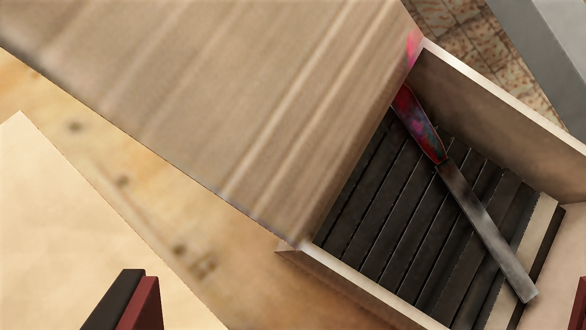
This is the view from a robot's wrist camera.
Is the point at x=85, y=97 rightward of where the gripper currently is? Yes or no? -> no
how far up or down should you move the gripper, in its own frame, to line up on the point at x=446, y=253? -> down 9.6 cm
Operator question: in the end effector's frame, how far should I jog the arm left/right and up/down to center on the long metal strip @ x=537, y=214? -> right 14.6 cm, then down 7.5 cm
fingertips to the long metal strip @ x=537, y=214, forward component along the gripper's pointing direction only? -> 18.8 cm
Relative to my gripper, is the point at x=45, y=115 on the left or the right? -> left
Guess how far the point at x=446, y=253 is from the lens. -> 31.3 cm
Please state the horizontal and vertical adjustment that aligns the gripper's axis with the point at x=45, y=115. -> left 17.5 cm, then down 1.2 cm
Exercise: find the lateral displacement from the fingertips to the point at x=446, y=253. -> right 8.4 cm
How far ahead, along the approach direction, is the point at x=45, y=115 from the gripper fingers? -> 20.4 cm
